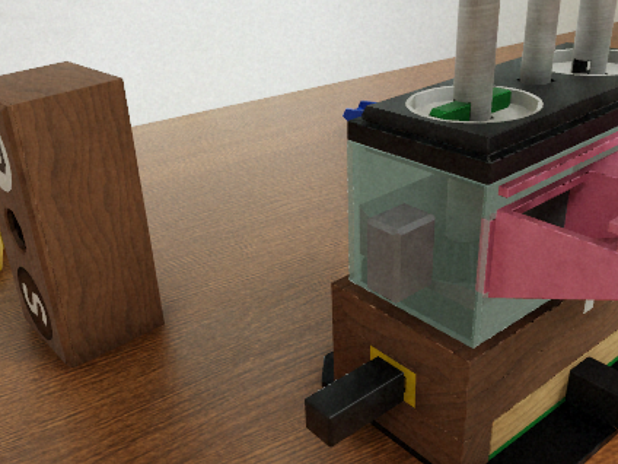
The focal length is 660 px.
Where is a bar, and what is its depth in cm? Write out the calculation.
Pixel: (357, 387)
Edges: (308, 428), (401, 370)
Size in the image = sqrt((401 - 308)^2 + (428 - 370)^2) = 110 px
Physical size: about 3.8 cm
Distance from the camera = focal length * physical size / size in the image = 660 * 3.8 / 110 = 22.8 cm
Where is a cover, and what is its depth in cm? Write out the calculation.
Pixel: (99, 283)
Edges: (37, 67), (113, 348)
Size in the image = sqrt((113 - 37)^2 + (348 - 67)^2) = 291 px
Physical size: about 13.4 cm
Distance from the camera = focal length * physical size / size in the image = 660 * 13.4 / 291 = 30.4 cm
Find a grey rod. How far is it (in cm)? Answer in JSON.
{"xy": [591, 29], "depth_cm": 23.7}
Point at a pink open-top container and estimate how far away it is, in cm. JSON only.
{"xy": [614, 202], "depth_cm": 20.7}
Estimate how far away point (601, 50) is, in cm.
24.0
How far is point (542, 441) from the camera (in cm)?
24.1
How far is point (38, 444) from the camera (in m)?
0.266
